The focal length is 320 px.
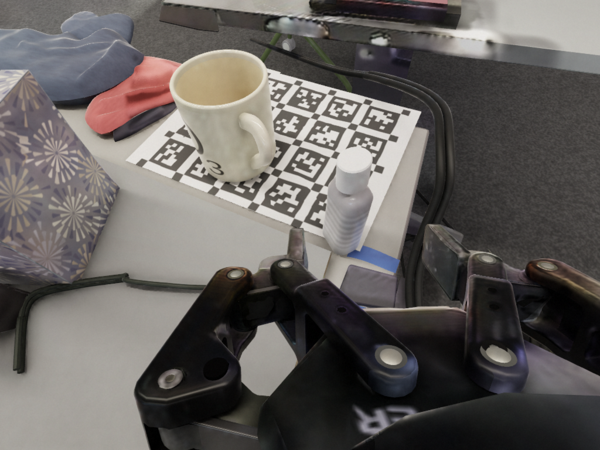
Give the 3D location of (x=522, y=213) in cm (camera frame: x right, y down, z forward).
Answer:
(81.2, -4.2, 117.2)

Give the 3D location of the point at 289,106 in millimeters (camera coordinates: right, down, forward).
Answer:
(-13, -148, 401)

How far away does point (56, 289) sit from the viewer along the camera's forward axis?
0.892 feet

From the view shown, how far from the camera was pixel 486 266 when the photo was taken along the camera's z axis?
11.6 cm

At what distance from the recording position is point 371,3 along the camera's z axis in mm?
462

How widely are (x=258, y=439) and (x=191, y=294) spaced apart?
21.7 cm

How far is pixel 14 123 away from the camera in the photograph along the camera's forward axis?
21.9 cm

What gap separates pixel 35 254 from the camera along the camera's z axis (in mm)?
236

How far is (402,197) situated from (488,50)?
32.1cm

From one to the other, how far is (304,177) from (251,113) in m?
0.090

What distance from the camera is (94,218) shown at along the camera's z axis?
0.296m

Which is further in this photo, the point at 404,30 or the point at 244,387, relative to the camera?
the point at 404,30

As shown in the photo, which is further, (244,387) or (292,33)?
(292,33)

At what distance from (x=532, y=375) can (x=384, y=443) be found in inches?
2.18

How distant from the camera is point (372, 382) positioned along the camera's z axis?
7.1 cm

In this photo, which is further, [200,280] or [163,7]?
[163,7]

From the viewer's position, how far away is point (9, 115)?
21.5 cm
